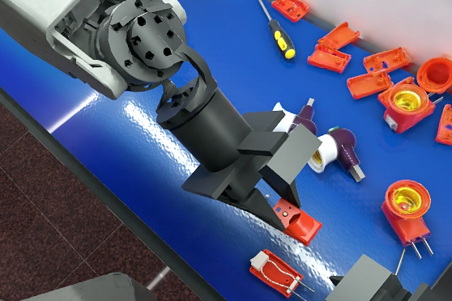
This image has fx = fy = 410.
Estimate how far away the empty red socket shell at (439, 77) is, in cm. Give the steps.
True span: about 4.4 cm
Edge pixels: (424, 62), (449, 87)
Span in pixels = sqrt((449 - 424)^2 + (87 - 62)^2) = 35 px
Distance = focal length * true span / span in pixels = 410 * 4.4 / 35 = 51.5 cm
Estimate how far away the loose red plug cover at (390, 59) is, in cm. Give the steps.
True span: about 5.3 cm
Edge pixels: (365, 68), (405, 55)
Span in pixels = sqrt((405 - 365)^2 + (68 - 55)^2) = 42 px
Distance = focal length * true span / span in pixels = 410 * 5.3 / 42 = 51.7 cm
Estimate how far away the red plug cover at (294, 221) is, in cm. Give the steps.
True span: about 3.0 cm
Edge pixels: (285, 234), (302, 210)
Span in pixels = sqrt((302 - 285)^2 + (234 - 210)^2) = 29 px
Distance = focal length * true span / span in pixels = 410 * 3.0 / 29 = 42.4 cm
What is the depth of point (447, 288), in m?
0.418
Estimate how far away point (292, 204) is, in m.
0.435
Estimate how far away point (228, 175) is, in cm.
35.3
